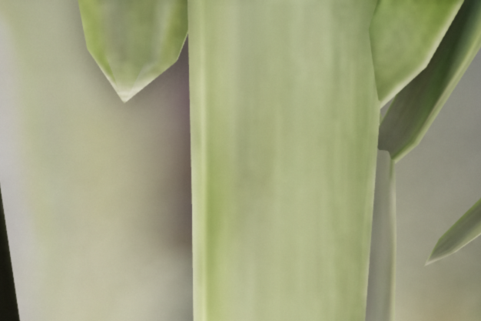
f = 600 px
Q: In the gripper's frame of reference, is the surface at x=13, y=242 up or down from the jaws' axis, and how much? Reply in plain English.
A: The up/down move of the end effector in its own frame that lines it up with the surface at x=13, y=242 is 1.4 cm down.
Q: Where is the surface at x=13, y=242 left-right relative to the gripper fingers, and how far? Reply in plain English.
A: The horizontal offset in the image from the tool tip to the surface at x=13, y=242 is 4.7 cm left.
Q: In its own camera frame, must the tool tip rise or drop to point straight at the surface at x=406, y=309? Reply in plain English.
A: In the gripper's camera frame, the direction toward the surface at x=406, y=309 is down.
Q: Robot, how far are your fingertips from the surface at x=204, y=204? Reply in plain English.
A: Measured at the fingertips, my distance to the surface at x=204, y=204 is 1.7 cm.
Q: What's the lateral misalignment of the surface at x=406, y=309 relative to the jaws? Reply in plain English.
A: To be in line with the surface at x=406, y=309, the fingertips should slide 2.9 cm right.
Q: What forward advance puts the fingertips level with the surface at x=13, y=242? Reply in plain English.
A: Only counting the approach direction, the surface at x=13, y=242 is forward of the fingertip plane by 4.2 cm.
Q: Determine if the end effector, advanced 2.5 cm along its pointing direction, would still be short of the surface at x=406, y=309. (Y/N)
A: Y
